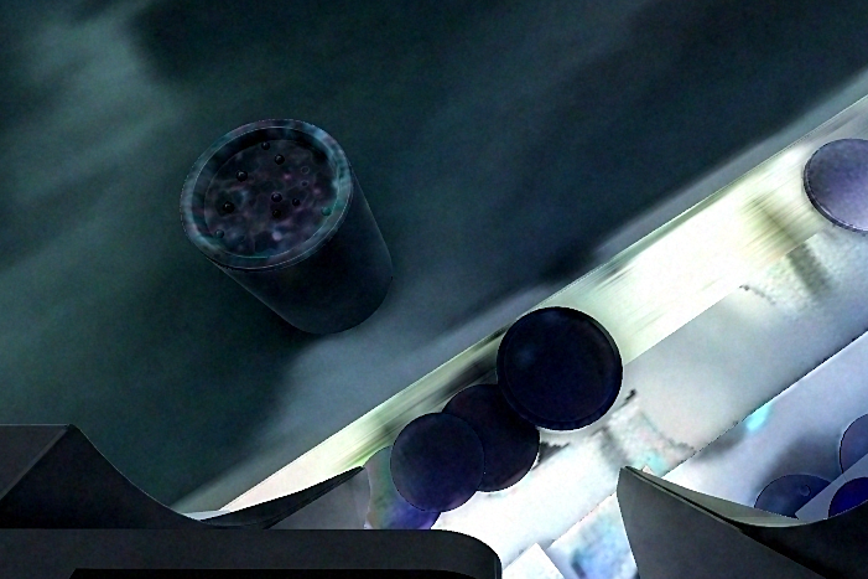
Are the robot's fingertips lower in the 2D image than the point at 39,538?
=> Nope.
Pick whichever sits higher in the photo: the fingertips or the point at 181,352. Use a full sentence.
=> In the photo, the point at 181,352 appears higher than the fingertips.
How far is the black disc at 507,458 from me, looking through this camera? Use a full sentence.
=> The black disc at 507,458 lies at roughly 24.6 cm from the camera.
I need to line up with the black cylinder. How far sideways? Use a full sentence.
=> To line the gripper up with the black cylinder, it needs to move 7.8 cm left.
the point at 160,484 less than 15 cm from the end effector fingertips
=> Nope
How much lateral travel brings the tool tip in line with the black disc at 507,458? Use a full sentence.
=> For the fingers to line up with the black disc at 507,458, the hand should shift 1.0 cm right.
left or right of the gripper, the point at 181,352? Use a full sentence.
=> In the photo, the point at 181,352 is found to the left of the gripper.
